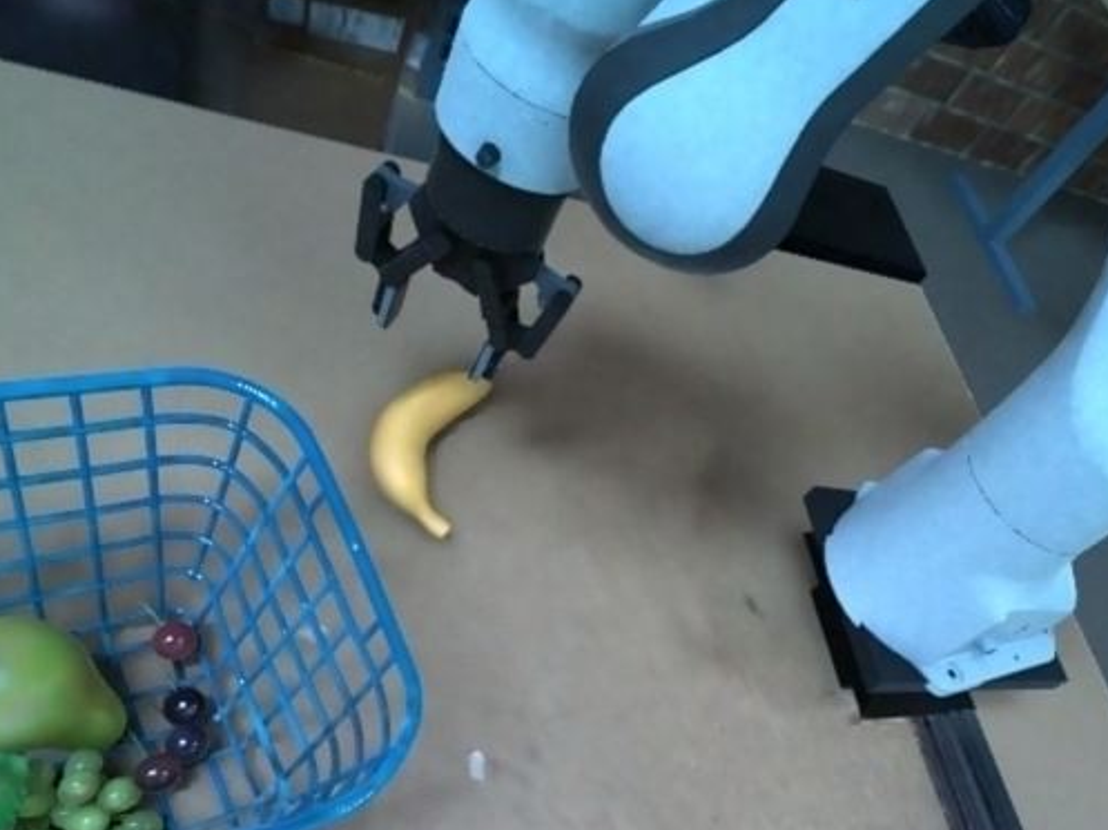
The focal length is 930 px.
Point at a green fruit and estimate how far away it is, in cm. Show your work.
Position in the image: (52, 708)
Endpoints: (31, 618), (31, 751)
Size in pixels = 751 - 618 = 133 px
Actual size ≈ 6.7 cm
Depth = focal length · actual size / size in pixels = 930 · 6.7 / 133 = 46.8 cm
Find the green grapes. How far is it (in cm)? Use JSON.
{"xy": [7, 799], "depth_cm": 43.3}
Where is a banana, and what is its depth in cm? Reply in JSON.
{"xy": [440, 396], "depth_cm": 71.2}
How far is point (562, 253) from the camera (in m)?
0.925
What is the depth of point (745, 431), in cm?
90.9
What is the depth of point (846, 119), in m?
0.340
